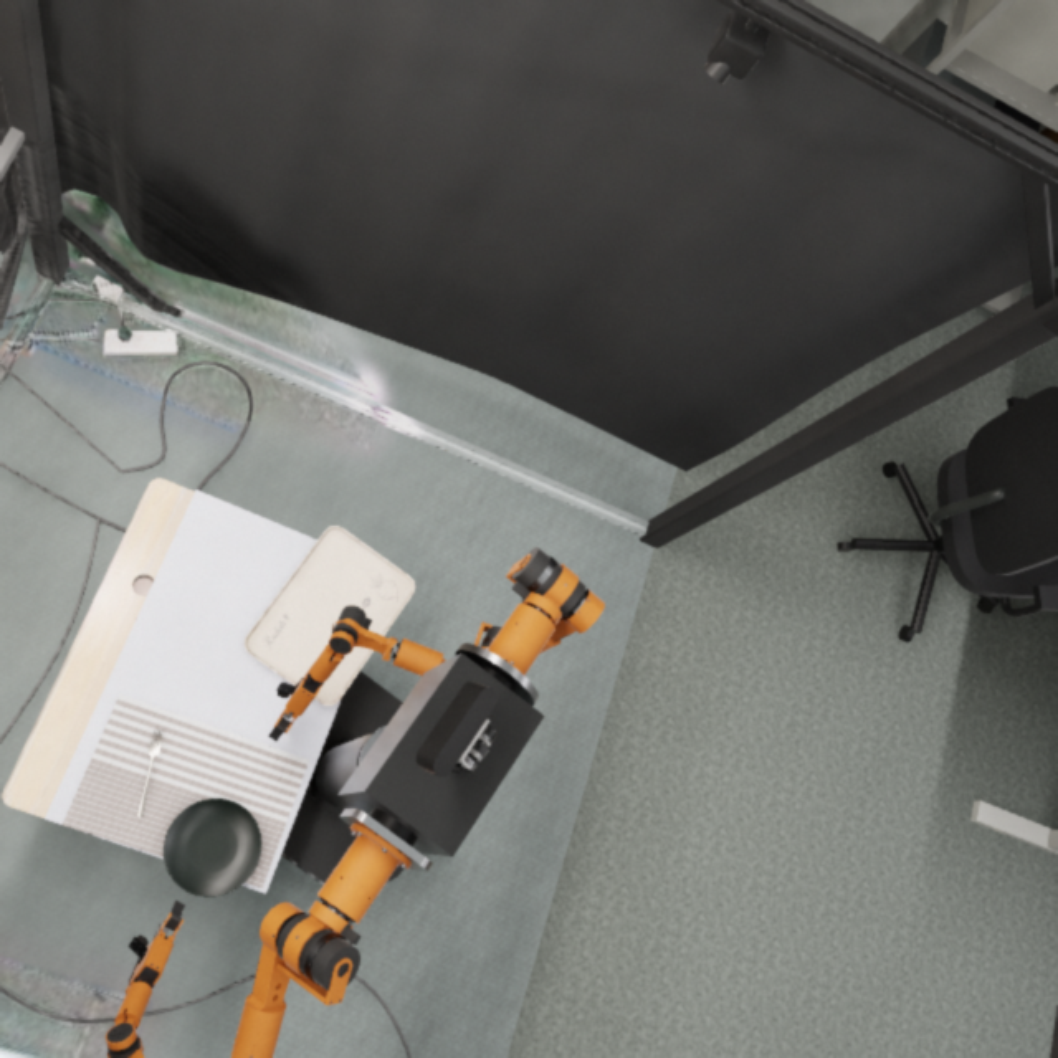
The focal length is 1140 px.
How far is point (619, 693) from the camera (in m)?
3.56
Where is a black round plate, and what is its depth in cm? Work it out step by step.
Position in the image: (210, 865)
Endpoints: (213, 798), (213, 897)
Span in the image = 897 - 798 = 99 px
Physical span ≈ 20.8 cm
Distance from the camera = focal length × physical span / span in the image = 1140 × 20.8 / 99 = 239.5 cm
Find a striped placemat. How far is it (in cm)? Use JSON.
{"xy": [217, 762], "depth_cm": 255.0}
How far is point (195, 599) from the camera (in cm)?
262.3
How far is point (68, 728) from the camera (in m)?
2.49
